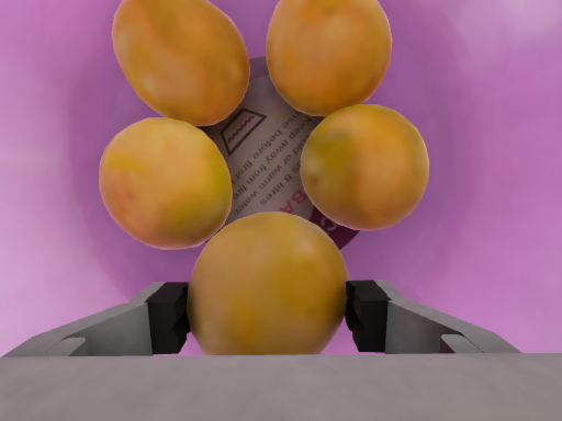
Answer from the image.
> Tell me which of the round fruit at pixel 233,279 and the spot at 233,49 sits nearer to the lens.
the round fruit at pixel 233,279
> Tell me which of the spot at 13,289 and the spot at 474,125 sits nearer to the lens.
the spot at 13,289
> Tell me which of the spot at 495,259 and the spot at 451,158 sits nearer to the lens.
the spot at 495,259
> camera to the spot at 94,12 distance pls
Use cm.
around 12.9 cm
